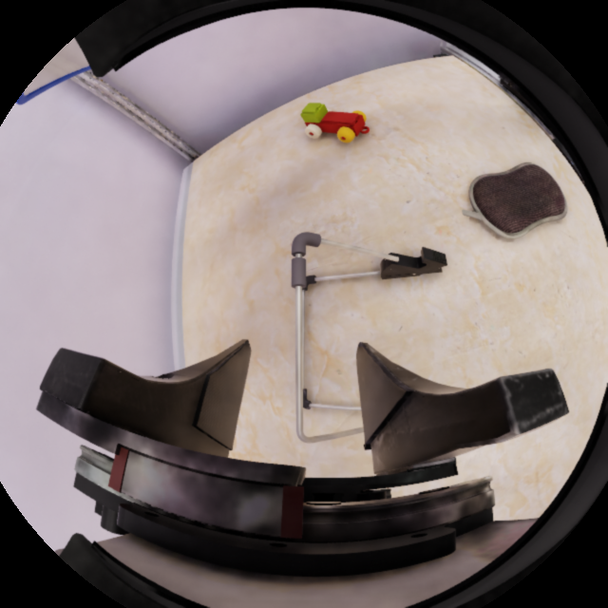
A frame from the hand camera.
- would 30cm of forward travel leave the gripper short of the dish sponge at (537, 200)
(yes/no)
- No
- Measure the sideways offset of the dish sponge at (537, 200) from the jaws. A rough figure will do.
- Right: 28cm
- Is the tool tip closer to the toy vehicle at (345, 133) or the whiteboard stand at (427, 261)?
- The whiteboard stand
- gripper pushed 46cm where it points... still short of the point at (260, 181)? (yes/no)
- No
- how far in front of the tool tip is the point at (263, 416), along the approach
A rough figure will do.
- Roughly 1cm
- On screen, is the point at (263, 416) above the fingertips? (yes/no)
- No
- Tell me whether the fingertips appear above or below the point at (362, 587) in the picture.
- Above
